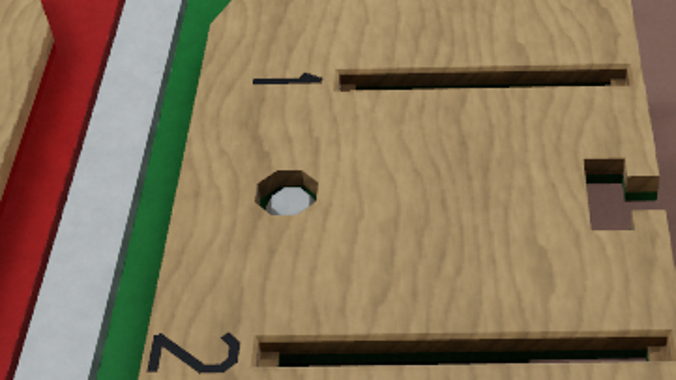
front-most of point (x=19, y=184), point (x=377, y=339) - point (x=377, y=339)
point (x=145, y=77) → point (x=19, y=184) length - 1.7 inches
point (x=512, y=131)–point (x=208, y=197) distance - 2.7 inches
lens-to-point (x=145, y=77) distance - 12.5 inches
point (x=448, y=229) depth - 10.4 inches
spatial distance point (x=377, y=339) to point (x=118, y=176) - 3.2 inches
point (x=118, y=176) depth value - 11.6 inches
